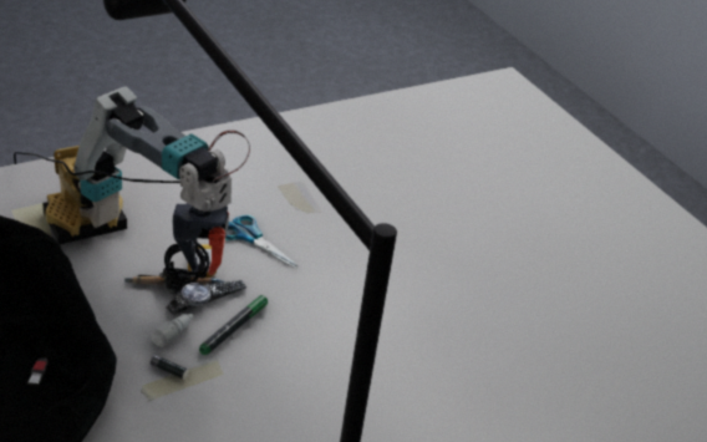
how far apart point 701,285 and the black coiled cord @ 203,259 0.74 metres
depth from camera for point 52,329 1.28 metres
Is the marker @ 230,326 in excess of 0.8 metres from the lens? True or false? True
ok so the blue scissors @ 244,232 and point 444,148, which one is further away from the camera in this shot Point 444,148
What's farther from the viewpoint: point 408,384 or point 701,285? Point 701,285
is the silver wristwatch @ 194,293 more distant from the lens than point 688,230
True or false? False
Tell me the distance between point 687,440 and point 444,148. 0.66 metres
